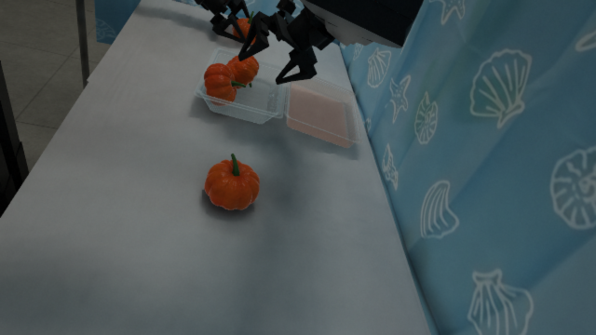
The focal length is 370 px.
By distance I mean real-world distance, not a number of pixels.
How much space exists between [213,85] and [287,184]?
25.1 cm

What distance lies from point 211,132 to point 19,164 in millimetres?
396

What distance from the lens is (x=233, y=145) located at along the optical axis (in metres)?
0.727

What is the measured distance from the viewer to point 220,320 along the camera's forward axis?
1.549ft

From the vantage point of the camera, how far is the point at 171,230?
0.547 metres

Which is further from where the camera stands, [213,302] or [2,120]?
[2,120]

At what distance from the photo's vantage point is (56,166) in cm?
57.0

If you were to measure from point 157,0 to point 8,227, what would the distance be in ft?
2.798

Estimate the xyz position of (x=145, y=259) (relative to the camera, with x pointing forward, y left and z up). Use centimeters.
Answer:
(50.3, 20.5, -12.4)

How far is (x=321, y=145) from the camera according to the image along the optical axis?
814mm

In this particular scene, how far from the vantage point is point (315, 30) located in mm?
635

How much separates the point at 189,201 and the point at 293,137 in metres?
0.293

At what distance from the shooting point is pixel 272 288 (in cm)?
52.7

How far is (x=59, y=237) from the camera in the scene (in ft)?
1.604

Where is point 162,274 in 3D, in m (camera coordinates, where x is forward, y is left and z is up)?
(0.494, 0.180, -0.141)

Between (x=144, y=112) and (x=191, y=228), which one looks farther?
(x=144, y=112)

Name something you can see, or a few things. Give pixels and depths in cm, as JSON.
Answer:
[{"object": "orange pumpkin", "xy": [221, 81], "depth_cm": 74.3}]

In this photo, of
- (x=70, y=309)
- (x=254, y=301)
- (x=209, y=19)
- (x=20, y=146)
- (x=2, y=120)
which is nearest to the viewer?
(x=70, y=309)
